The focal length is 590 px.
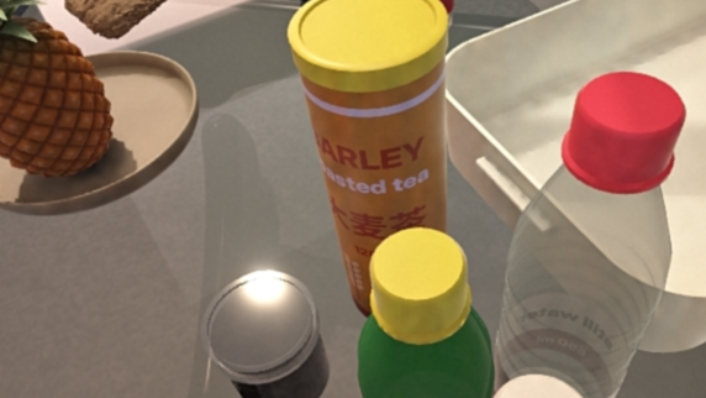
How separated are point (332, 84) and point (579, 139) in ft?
0.35

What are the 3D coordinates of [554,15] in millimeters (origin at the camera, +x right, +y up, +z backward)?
(158, 144, -463)

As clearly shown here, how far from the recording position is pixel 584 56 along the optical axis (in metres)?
0.50

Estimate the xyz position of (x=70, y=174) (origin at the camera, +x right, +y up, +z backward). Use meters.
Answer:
(-0.232, 0.019, -0.511)

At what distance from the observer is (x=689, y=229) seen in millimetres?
396

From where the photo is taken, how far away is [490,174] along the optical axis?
0.38 m

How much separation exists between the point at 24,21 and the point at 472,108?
1.105 feet

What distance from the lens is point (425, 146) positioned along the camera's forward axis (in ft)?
0.90

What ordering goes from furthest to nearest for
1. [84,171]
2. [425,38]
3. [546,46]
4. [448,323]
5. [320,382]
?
[84,171] > [546,46] > [320,382] > [425,38] > [448,323]

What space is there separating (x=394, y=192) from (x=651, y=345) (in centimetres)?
18.2

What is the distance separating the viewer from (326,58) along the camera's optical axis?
0.24m

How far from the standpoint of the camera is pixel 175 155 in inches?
19.72

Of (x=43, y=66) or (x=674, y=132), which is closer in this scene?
(x=674, y=132)

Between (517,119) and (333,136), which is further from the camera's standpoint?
(517,119)

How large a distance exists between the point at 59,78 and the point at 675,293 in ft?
1.38

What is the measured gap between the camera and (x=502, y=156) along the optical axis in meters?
0.36

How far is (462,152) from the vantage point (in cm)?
42.7

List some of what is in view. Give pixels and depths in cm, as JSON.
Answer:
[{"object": "orange pineapple", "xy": [48, 115], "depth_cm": 44.4}]
